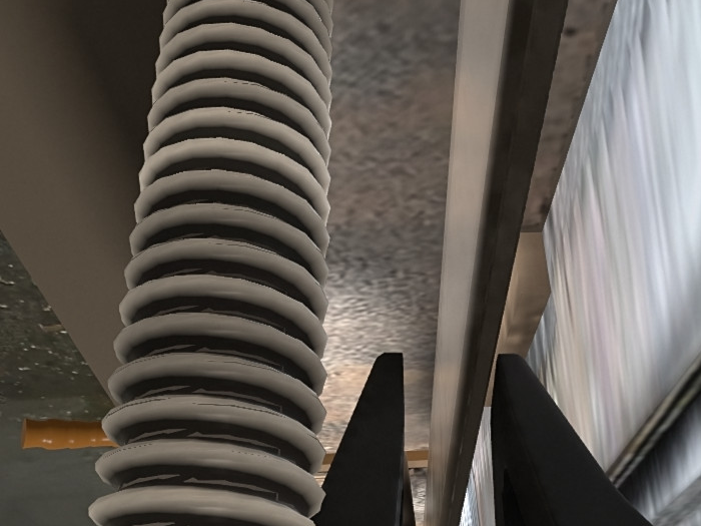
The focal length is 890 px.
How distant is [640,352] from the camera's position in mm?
98

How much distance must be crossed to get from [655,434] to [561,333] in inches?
1.40

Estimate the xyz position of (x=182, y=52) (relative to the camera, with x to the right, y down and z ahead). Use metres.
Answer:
(-0.011, -0.013, 0.057)

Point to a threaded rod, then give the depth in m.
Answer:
(238, 334), 0.045 m

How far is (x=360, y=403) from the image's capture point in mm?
103

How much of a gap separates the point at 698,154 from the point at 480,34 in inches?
0.92

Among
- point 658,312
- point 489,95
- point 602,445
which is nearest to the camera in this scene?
point 489,95

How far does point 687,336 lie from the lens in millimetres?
85

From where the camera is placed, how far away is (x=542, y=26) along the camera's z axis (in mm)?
70

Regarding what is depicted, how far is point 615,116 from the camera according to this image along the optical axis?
0.350 feet

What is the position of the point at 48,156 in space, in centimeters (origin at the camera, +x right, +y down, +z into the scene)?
(-4.1, -1.5, 12.4)

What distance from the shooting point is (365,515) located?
82mm

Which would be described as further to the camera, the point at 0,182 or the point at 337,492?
the point at 0,182

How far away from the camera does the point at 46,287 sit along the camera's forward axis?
0.507 ft

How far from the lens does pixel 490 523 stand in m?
0.21

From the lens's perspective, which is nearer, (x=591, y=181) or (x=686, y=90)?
(x=686, y=90)

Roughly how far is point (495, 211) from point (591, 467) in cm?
2.8
